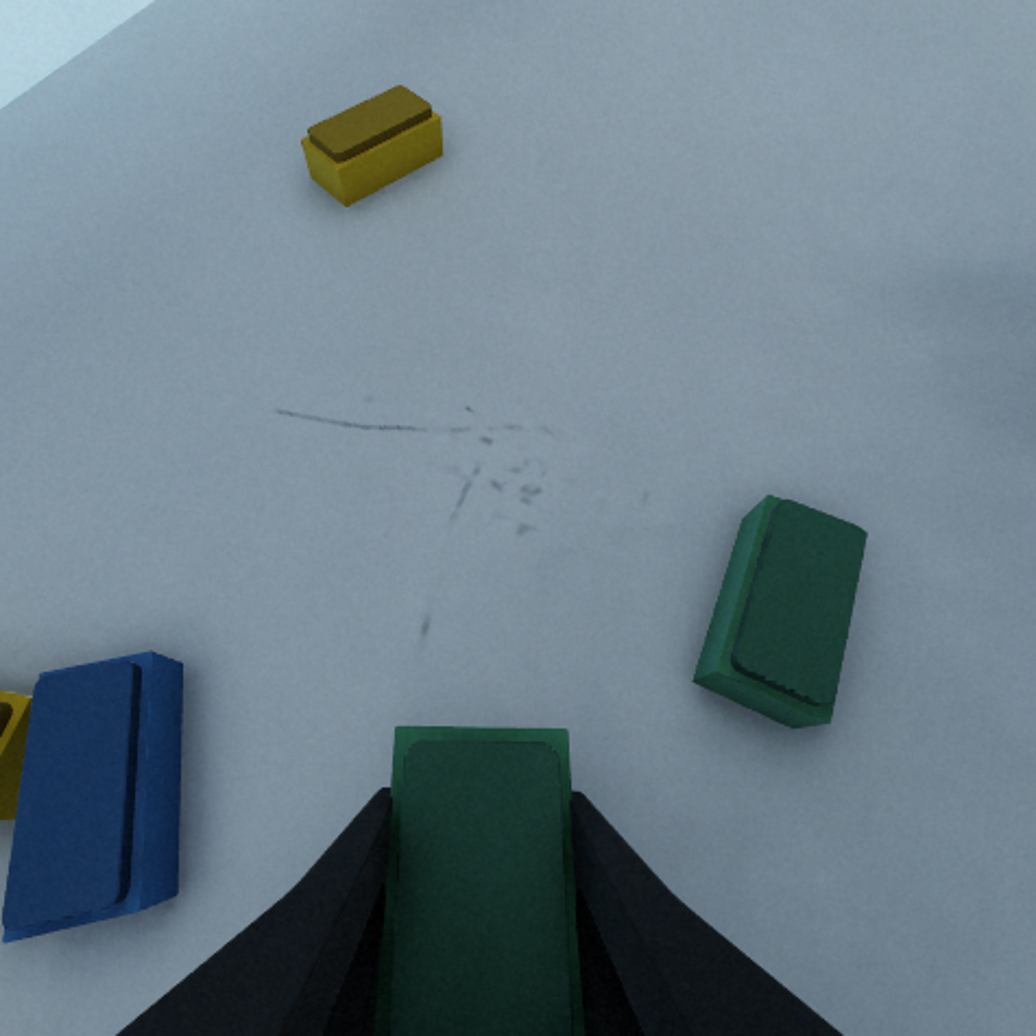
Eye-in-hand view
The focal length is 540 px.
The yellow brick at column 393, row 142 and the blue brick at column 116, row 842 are 29.6cm apart.
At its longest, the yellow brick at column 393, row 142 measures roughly 7.1cm.
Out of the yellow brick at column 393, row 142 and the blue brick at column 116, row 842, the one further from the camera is the yellow brick.
